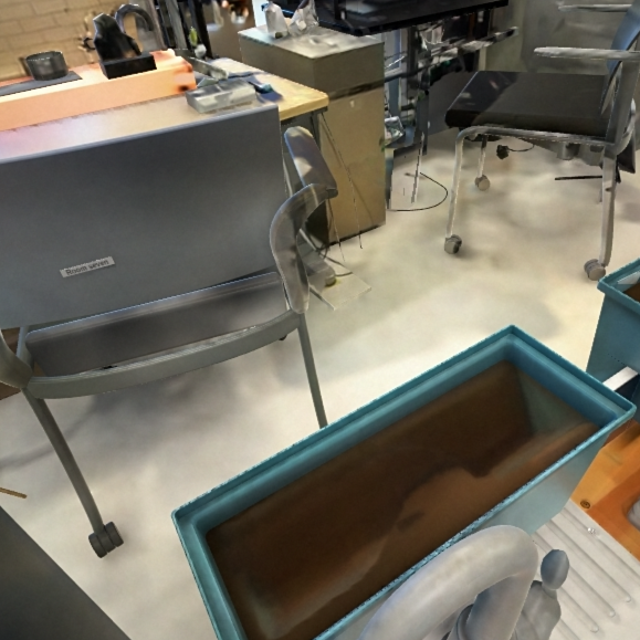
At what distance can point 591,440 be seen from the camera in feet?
0.929

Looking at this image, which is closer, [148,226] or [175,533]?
[148,226]

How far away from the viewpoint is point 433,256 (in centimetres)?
174.0

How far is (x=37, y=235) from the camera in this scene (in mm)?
726

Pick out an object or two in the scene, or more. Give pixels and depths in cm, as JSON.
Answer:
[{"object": "rolling chair", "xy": [574, 102], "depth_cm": 145.7}, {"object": "faucet", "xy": [420, 608], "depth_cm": 18.7}, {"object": "tap lever", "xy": [551, 584], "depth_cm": 30.5}]

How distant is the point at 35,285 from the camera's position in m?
0.795

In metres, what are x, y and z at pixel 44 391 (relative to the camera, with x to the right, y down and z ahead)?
(-0.449, 0.117, 0.845)

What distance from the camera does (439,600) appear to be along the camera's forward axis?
187 millimetres

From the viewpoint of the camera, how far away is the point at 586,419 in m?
0.323

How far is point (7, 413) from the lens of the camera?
1.366m

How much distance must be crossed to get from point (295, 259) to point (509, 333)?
473 mm

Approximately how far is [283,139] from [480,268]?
29.68 inches

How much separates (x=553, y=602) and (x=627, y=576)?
106 millimetres

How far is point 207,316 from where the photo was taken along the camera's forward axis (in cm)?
90.8

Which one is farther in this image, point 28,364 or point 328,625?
point 28,364

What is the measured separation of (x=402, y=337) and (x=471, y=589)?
1.270 metres

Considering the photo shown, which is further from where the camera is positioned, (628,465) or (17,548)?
(628,465)

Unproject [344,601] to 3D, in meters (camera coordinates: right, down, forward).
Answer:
(0.012, 0.140, 0.254)
